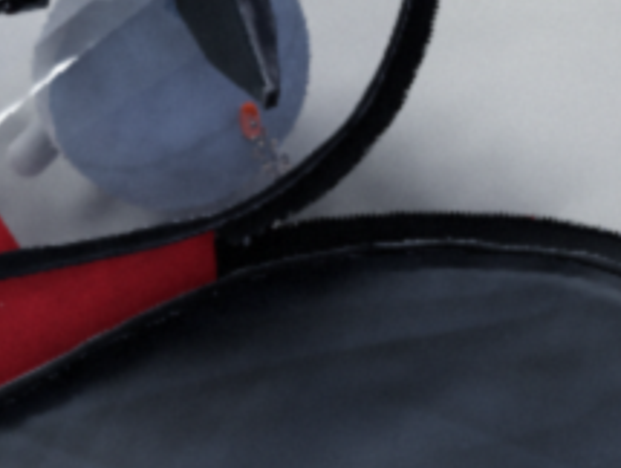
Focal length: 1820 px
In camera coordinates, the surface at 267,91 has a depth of 0.42 m.
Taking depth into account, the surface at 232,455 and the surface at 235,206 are 0.07 m apart.
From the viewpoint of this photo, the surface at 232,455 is 0.42 m away.
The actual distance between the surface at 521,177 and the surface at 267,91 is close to 0.14 m.
